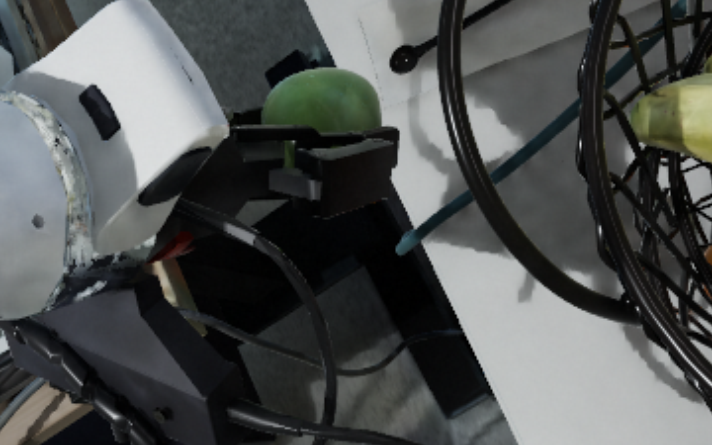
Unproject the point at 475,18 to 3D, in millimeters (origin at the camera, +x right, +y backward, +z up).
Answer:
(83, -738, 142)

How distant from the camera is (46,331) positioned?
17.79 inches

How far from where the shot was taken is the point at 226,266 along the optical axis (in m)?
1.486

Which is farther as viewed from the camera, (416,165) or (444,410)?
(444,410)

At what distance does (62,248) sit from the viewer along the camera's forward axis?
0.371m

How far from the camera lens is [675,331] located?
0.339 metres

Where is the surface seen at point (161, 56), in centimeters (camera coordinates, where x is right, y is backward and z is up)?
(-6.9, -36.7, 5.9)

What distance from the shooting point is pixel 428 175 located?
75.2 centimetres

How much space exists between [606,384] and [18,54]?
23.19 inches

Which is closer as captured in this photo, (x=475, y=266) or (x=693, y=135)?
(x=693, y=135)

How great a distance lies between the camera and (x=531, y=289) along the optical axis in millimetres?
709

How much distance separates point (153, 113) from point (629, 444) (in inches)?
16.64

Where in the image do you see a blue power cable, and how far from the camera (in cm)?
(574, 115), 63.5 cm

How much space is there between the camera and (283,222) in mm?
1672

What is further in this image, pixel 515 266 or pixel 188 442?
pixel 515 266

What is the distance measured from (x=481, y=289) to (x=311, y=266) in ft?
3.051

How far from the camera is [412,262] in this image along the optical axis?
1592 mm

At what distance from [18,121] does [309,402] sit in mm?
1392
